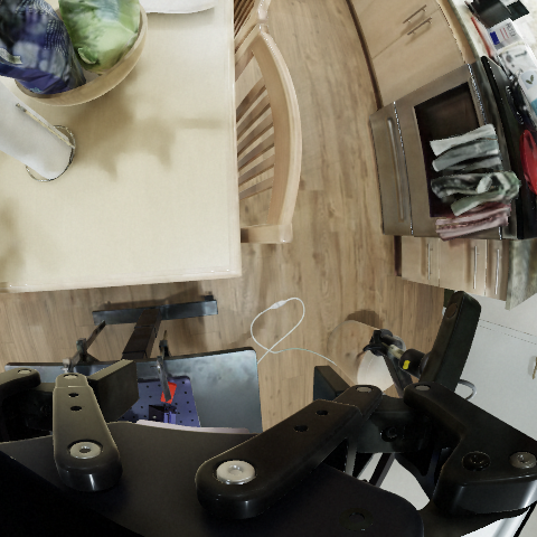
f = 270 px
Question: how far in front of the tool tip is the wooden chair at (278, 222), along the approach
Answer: ~0.312 meters

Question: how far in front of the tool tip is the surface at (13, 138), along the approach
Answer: ~0.091 meters

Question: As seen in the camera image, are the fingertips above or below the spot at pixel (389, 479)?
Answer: above

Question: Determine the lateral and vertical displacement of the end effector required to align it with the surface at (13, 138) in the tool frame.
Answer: left: 0.322 meters, then up: 0.249 meters

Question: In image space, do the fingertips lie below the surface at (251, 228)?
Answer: yes

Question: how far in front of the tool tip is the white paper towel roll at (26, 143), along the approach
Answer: ~0.123 meters

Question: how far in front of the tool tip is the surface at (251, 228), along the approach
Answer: ~0.410 meters

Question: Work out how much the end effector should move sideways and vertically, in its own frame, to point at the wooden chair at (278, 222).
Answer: right: 0.056 meters, then up: 0.164 meters

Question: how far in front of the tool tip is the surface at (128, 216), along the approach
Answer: ~0.336 meters

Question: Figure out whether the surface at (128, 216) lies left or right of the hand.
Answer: left

